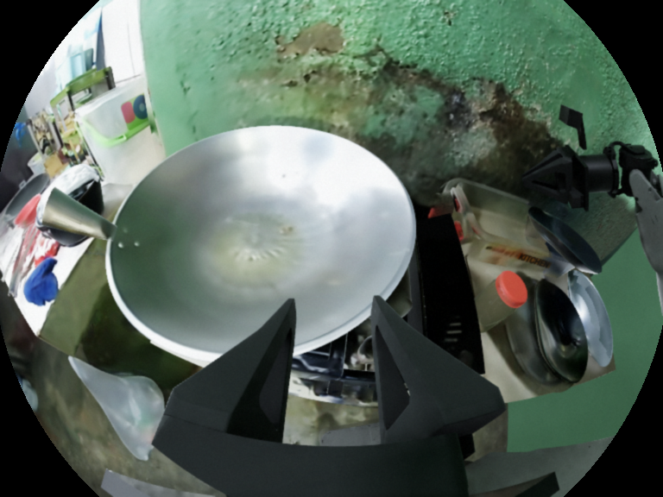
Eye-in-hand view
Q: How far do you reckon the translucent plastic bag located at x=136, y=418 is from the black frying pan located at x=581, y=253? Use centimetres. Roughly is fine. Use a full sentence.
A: The straight-line distance between the translucent plastic bag located at x=136, y=418 and the black frying pan located at x=581, y=253 is 123 centimetres.
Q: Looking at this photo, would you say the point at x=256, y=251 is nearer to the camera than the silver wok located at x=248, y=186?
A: Yep.
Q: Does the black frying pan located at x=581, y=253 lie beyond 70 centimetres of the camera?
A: Nope.
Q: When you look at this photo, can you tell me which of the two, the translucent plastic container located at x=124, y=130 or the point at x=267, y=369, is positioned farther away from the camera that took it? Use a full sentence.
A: Of the pair the translucent plastic container located at x=124, y=130 and the point at x=267, y=369, the one farther out is the translucent plastic container located at x=124, y=130.
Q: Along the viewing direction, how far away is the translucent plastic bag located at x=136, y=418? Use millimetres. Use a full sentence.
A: From the viewpoint of this photo, the translucent plastic bag located at x=136, y=418 is 367 millimetres away.
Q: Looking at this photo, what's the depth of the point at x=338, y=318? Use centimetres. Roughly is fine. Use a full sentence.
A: The camera is separated from the point at x=338, y=318 by 16 centimetres.
